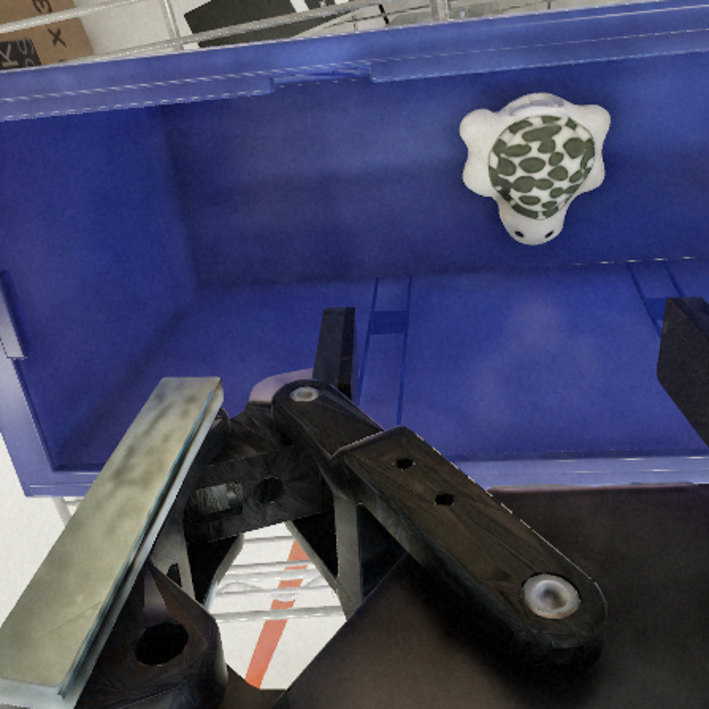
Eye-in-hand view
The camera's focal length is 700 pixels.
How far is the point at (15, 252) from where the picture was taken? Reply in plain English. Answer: The distance between the lens and the point at (15, 252) is 8.7 inches.
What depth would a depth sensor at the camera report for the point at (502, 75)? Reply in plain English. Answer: Seen from the camera, the point at (502, 75) lies at a depth of 11.2 inches.
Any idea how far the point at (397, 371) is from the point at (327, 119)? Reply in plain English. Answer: The estimated distance from the point at (327, 119) to the point at (397, 371) is 4.6 inches.
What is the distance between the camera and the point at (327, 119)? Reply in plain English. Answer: Seen from the camera, the point at (327, 119) lies at a depth of 11.9 inches.
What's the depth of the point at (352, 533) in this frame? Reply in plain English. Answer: As far as I can tell, the point at (352, 533) is 4.0 inches from the camera.
